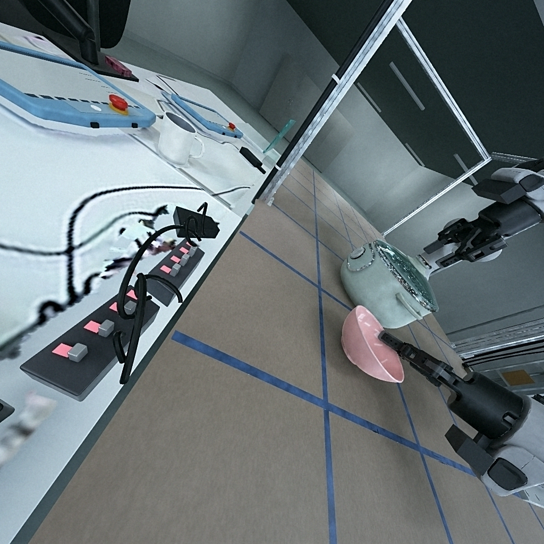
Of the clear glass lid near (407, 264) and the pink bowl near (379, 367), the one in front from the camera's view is the pink bowl.
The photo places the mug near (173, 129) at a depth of 44.5 centimetres.
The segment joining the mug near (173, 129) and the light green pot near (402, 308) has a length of 72.3 centimetres.
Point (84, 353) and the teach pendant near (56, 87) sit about 55.0 centimetres from each other.
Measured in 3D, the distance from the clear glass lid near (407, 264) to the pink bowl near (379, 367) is 30.2 centimetres.
